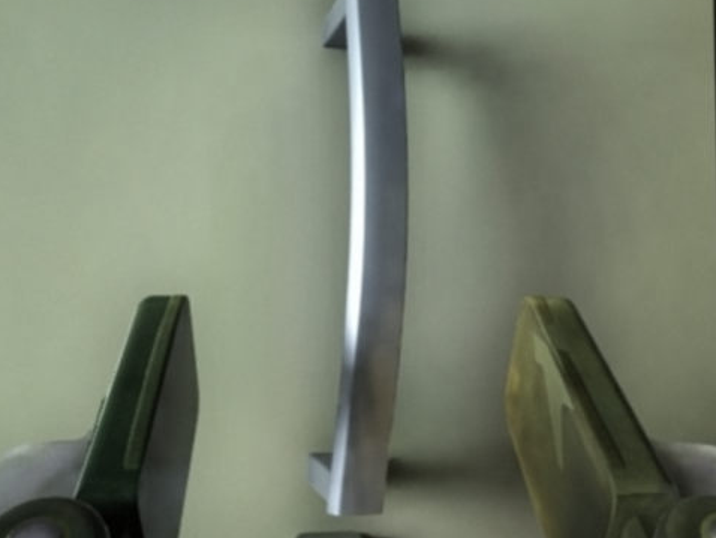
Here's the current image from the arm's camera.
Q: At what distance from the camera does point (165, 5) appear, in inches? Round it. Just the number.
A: 6
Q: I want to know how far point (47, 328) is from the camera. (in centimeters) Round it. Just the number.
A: 13
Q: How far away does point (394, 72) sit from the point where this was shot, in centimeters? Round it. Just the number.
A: 13
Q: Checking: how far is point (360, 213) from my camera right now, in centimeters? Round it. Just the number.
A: 12
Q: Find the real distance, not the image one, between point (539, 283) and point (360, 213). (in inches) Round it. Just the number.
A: 2
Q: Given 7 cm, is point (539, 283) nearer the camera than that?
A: nope
